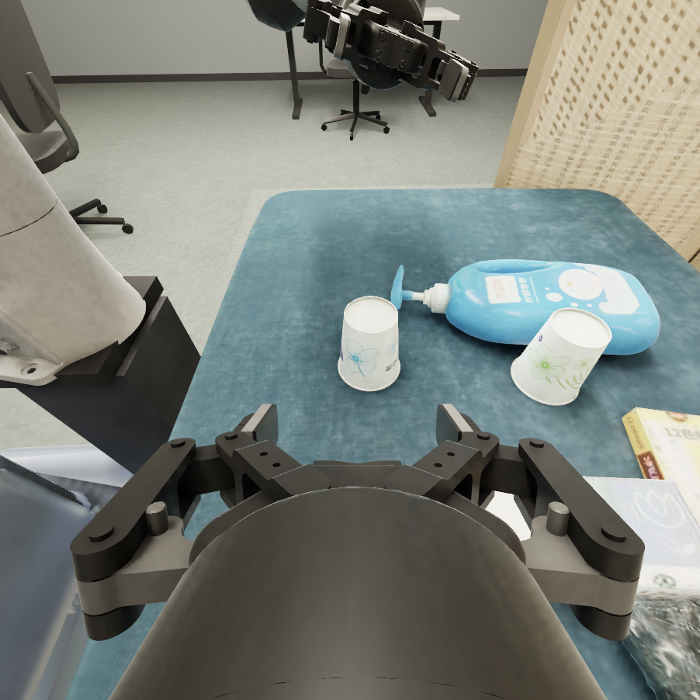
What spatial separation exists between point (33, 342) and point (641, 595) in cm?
55.1

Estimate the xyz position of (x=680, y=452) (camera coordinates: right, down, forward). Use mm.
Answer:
(293, 91, 290)

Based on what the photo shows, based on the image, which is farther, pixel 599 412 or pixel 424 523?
pixel 599 412

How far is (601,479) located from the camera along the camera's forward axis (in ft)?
0.834

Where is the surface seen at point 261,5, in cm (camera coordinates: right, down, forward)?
(-9.6, -37.9, 37.6)

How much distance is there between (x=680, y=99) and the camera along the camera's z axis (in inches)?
22.66

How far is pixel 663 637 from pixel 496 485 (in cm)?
19.2

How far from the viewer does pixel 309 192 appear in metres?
0.683

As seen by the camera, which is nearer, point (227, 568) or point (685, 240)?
point (227, 568)

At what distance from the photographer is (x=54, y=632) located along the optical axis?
35.3 centimetres

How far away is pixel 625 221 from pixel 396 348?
1.820 ft

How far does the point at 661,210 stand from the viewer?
712 millimetres

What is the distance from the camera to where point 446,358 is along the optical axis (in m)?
0.394

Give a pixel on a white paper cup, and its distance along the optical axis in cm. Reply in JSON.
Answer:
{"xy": [364, 361], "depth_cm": 33.7}

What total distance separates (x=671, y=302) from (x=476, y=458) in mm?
533

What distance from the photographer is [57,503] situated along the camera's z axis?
36.8 centimetres

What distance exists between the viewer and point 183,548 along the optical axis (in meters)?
0.088

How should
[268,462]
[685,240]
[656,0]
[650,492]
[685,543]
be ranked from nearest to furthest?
1. [268,462]
2. [685,543]
3. [650,492]
4. [656,0]
5. [685,240]
